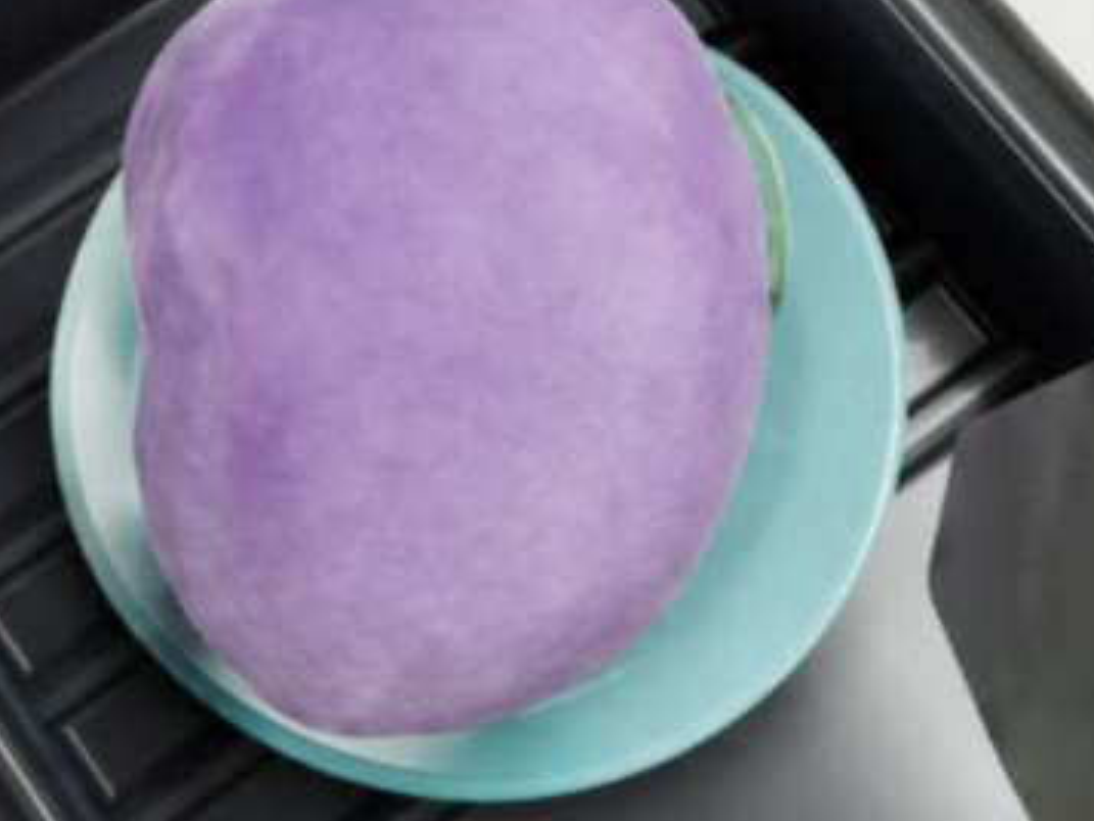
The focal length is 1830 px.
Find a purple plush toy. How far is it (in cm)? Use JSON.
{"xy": [363, 249], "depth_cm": 16.3}
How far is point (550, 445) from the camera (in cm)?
16.5
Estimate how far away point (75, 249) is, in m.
0.23
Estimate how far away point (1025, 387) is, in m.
0.23
